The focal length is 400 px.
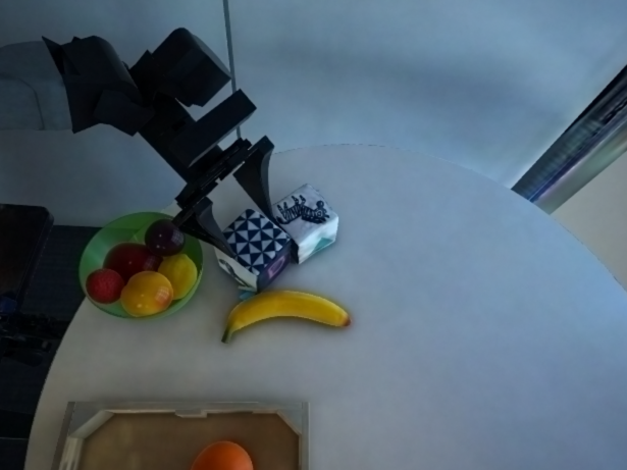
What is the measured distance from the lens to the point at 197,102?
44.1 centimetres

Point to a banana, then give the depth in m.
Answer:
[275,303], 0.569 m

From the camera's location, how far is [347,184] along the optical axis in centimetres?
72.5

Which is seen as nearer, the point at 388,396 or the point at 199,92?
the point at 199,92

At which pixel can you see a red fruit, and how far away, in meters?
(105, 289), 0.490 meters

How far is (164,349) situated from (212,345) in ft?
0.213

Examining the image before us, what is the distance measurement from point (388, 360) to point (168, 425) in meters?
0.307

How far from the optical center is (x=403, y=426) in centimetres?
54.6

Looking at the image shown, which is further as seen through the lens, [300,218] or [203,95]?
[300,218]

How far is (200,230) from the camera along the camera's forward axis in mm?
487

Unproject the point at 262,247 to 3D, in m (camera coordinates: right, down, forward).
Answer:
(-0.070, 0.017, 0.556)

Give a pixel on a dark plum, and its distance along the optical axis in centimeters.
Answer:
(167, 235), 53.3 centimeters

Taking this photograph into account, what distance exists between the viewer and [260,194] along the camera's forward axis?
1.727 ft

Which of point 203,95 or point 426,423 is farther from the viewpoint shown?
point 426,423

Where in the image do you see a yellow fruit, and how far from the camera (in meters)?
(154, 292), 0.494 meters

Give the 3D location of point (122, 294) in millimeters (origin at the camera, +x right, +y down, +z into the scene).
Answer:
(-232, 72, 495)

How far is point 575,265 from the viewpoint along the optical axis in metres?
0.693

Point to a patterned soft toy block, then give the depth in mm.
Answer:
(268, 257), 550 mm

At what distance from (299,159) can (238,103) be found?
0.342m

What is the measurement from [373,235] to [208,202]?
337mm

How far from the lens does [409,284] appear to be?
2.116 ft

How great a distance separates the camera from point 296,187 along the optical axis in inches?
28.00
